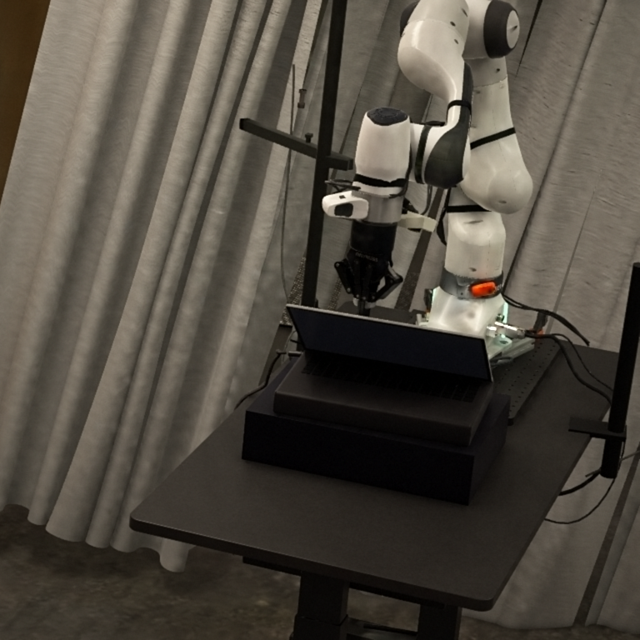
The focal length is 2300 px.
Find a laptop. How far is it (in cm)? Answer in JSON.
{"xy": [327, 380], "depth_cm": 395.9}
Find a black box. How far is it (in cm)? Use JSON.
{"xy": [402, 468], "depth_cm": 385.4}
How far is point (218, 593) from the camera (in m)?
5.194
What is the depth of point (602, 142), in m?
4.855
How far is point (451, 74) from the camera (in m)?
3.934
